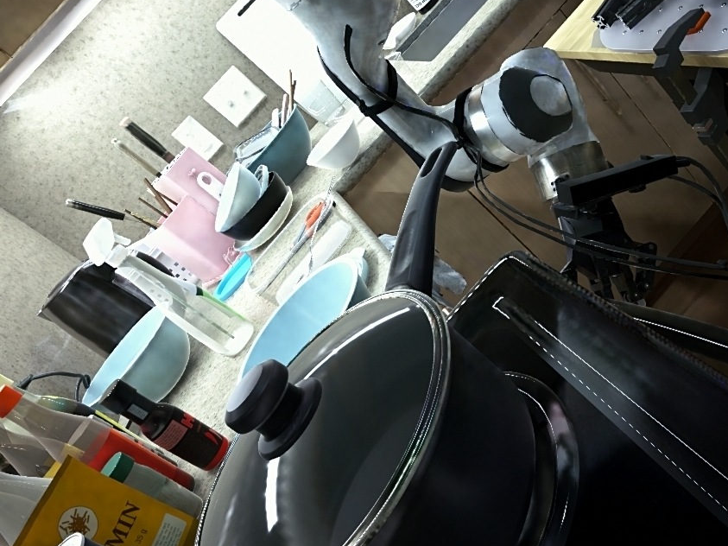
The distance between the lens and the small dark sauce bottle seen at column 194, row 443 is 77.9cm.
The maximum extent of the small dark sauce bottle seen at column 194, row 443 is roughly 13.0cm.
